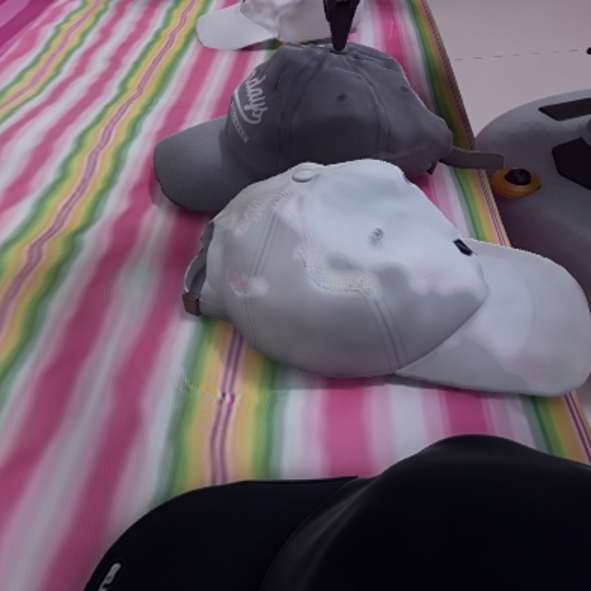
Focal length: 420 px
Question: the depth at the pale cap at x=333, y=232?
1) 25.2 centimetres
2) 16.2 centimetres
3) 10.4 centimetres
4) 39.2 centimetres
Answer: 1

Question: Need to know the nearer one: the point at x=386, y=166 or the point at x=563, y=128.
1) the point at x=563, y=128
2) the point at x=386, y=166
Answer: 2

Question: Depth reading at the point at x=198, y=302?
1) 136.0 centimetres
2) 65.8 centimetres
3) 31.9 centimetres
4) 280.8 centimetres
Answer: 3

